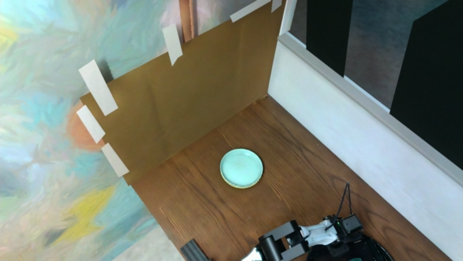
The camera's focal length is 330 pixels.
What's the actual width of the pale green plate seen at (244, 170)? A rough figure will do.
approx. 0.2 m
